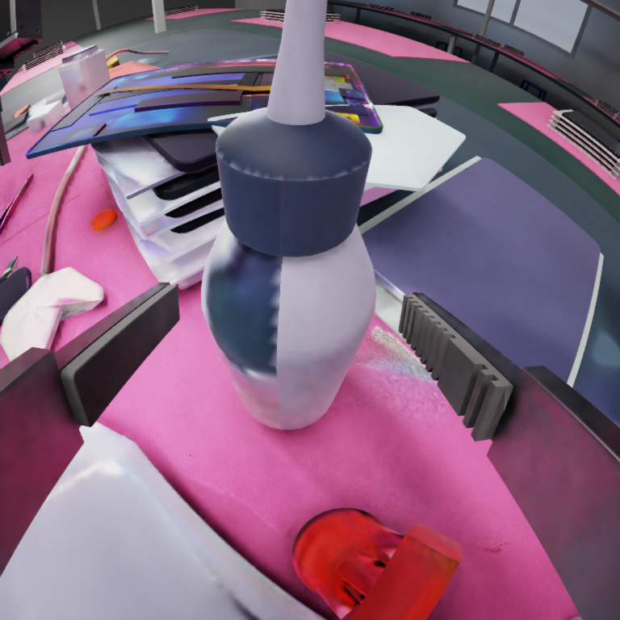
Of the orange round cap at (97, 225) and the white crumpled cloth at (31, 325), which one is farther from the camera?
orange round cap
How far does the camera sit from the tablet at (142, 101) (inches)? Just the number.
6.7
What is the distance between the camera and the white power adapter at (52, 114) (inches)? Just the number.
13.3
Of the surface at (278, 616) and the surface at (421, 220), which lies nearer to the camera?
surface at (278, 616)
